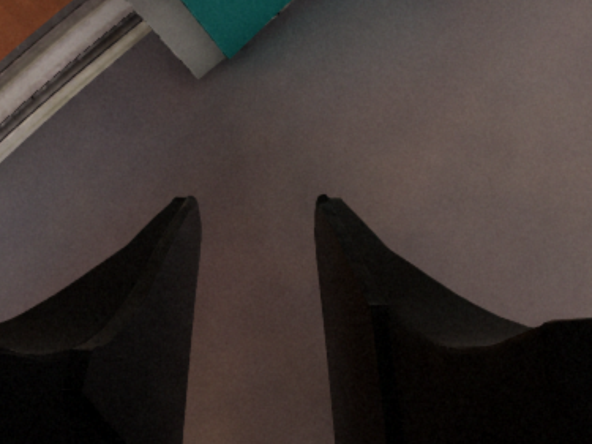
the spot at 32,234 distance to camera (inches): 9.7
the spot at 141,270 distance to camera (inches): 3.9
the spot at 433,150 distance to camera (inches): 8.5
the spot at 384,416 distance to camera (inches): 3.1
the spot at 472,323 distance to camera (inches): 3.0
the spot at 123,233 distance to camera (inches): 9.2
